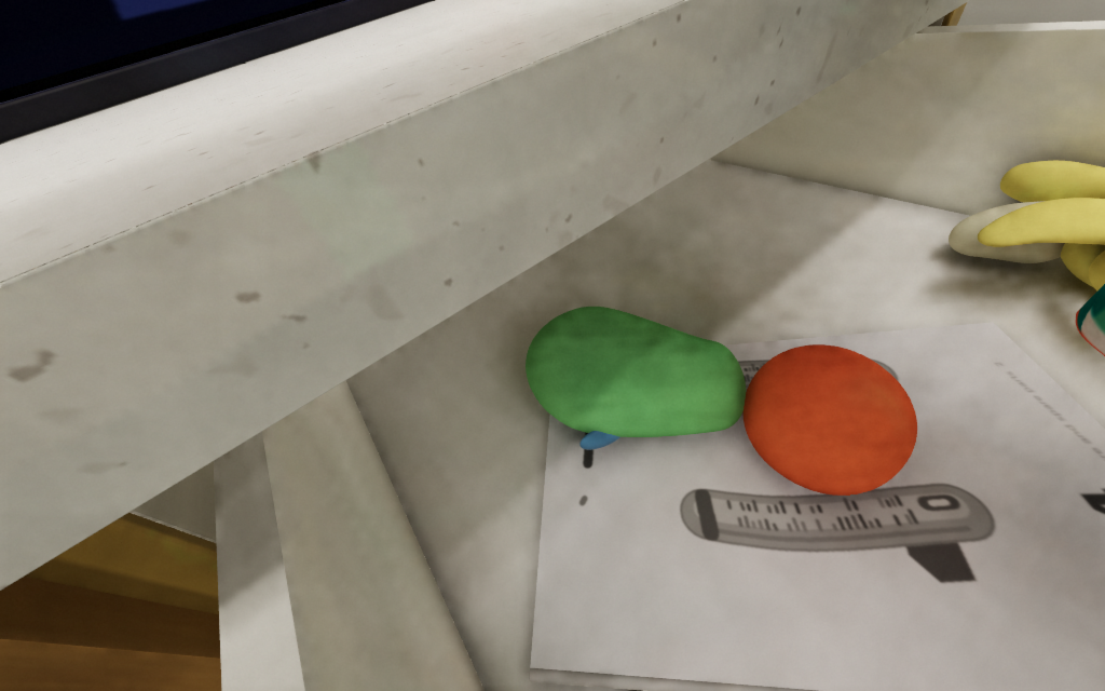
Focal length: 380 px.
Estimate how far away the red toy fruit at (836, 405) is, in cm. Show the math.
True size ≈ 5.2 cm
Edge pixels: (797, 484), (862, 355)
Apparent size = √((862 - 797)² + (484 - 355)²) = 144 px
Distance from the camera = focal length × true size / apparent size = 380 × 5.2 / 144 = 13.7 cm
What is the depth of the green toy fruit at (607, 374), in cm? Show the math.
True size ≈ 8.7 cm
Edge pixels: (529, 386), (734, 356)
Apparent size = √((734 - 529)² + (386 - 356)²) = 207 px
Distance from the camera = focal length × true size / apparent size = 380 × 8.7 / 207 = 16.0 cm
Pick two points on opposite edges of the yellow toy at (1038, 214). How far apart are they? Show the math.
True size ≈ 5.1 cm
Edge pixels: (1025, 263), (1053, 161)
Apparent size = √((1053 - 1025)² + (263 - 161)²) = 106 px
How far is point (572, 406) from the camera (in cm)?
15.8
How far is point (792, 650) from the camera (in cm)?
11.9
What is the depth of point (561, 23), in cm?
6.6
